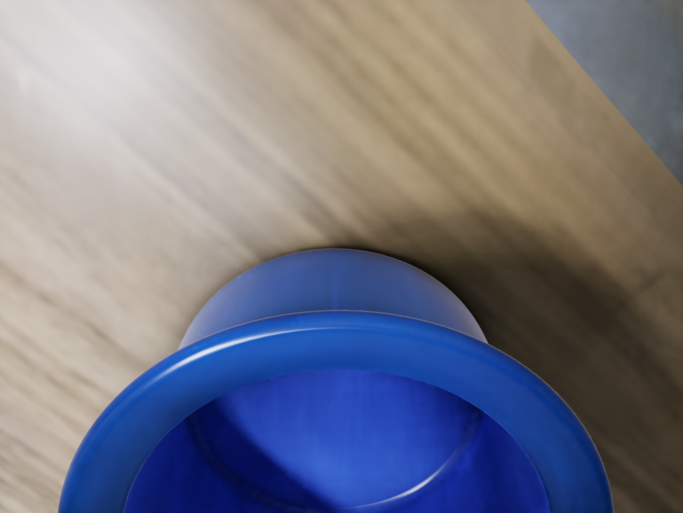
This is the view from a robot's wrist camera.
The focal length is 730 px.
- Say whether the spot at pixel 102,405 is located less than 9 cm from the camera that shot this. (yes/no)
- no
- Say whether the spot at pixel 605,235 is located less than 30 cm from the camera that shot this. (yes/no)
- yes
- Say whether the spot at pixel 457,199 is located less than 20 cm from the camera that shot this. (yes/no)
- yes
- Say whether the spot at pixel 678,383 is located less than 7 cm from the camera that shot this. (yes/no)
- no
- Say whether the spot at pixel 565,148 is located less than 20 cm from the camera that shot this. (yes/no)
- yes
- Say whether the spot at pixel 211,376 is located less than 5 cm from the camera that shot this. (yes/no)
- no
